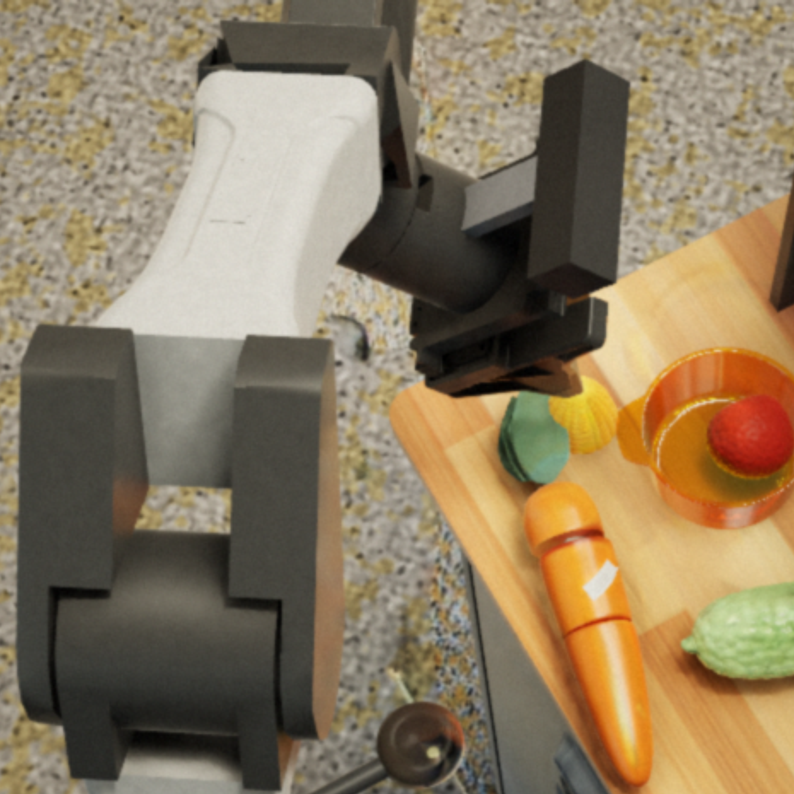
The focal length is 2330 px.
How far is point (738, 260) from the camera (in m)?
1.188
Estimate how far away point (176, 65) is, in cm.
190.0
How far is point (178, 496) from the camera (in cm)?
172.6
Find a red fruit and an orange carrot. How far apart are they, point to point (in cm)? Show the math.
Red fruit: pixel (736, 429), depth ≈ 109.8 cm
Orange carrot: pixel (596, 584), depth ≈ 107.2 cm
Gap in the image plane ≈ 9.8 cm
Depth gap = 109.8 − 107.2 = 2.6 cm
Distance = √(gap in the image plane² + depth gap²) = √(9.8² + 2.6²) = 10.1 cm
